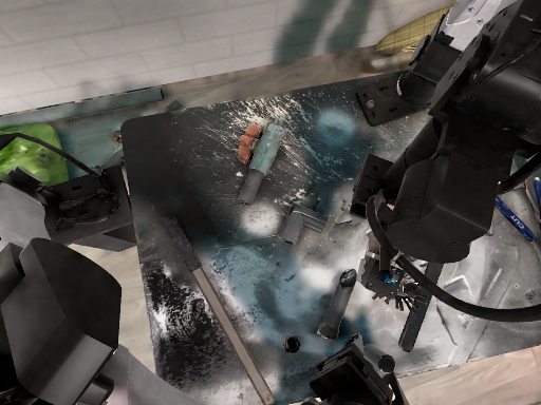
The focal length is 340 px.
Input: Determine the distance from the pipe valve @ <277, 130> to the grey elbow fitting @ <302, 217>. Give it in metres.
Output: 0.140 m
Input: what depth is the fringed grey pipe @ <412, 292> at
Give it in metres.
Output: 0.447 m
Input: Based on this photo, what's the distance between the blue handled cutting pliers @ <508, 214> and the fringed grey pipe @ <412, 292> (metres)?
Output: 0.222 m
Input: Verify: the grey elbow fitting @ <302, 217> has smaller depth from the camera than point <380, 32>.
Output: Yes
